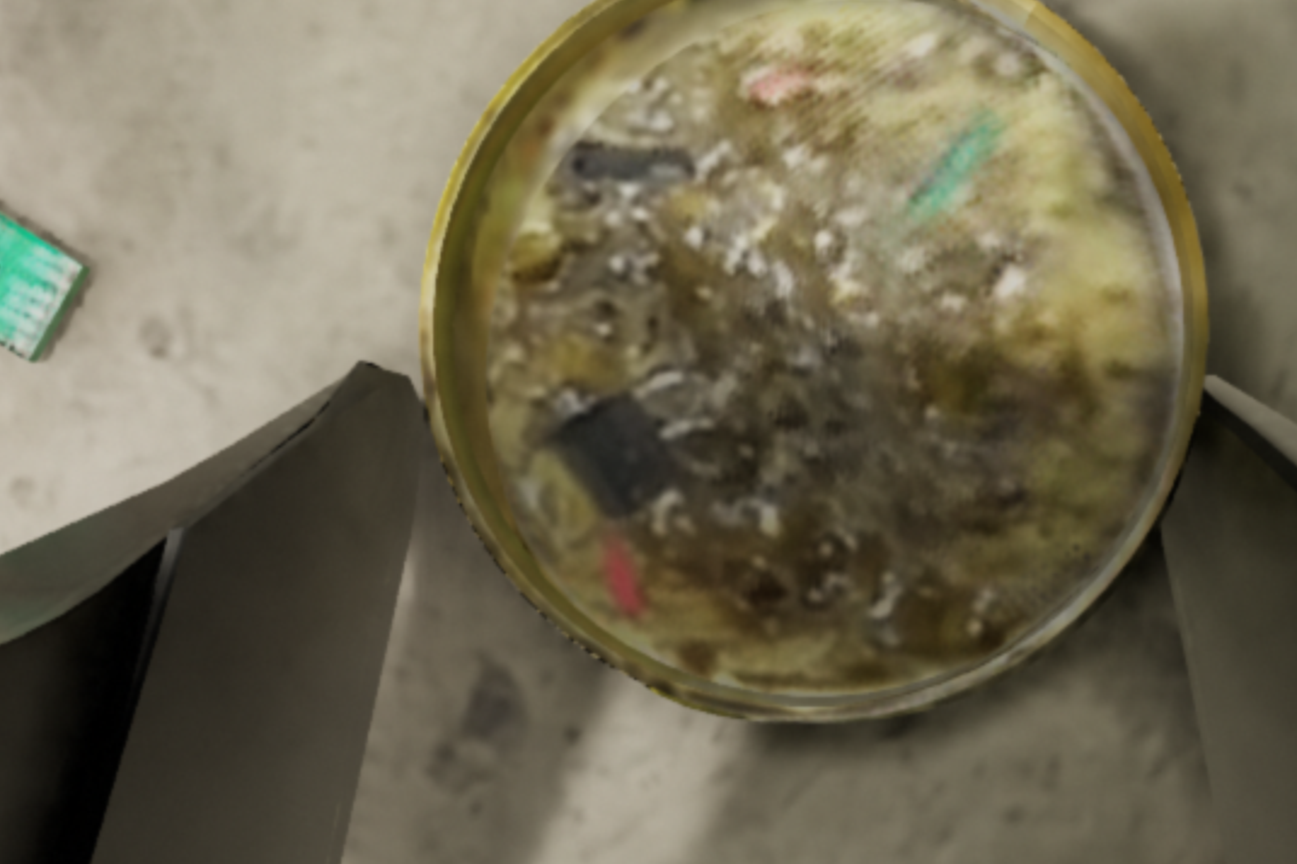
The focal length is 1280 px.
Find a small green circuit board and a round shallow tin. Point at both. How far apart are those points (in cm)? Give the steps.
Small green circuit board: pixel (10, 291), depth ≈ 16.0 cm
Round shallow tin: pixel (906, 444), depth ≈ 13.2 cm
Gap across the image ≈ 11.0 cm
Depth gap = 16.0 − 13.2 = 2.8 cm
Total distance = √(gap across the image² + depth gap²) = √(11.0² + 2.8²) = 11.4 cm
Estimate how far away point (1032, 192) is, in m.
0.13
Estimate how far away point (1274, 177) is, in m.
0.15
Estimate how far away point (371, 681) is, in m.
0.14
